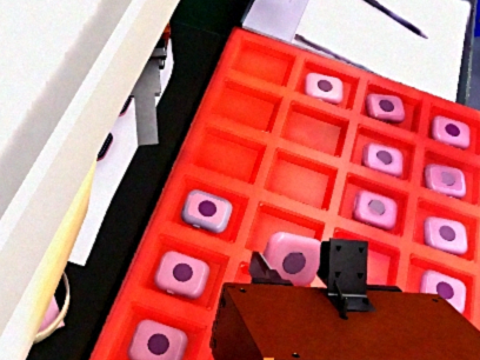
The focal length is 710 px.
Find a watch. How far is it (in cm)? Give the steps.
Position in the image: (455, 180)
Opposite edges: (424, 177), (465, 185)
Apparent size = sqrt((465 - 424)**2 + (185 - 177)**2) = 42 px
True size ~ 4.6 cm
Distance from the camera = focal length * true size / apparent size = 710 * 4.6 / 42 = 77.8 cm
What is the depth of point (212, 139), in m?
0.76
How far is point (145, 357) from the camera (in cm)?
59.0
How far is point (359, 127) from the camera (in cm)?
80.1
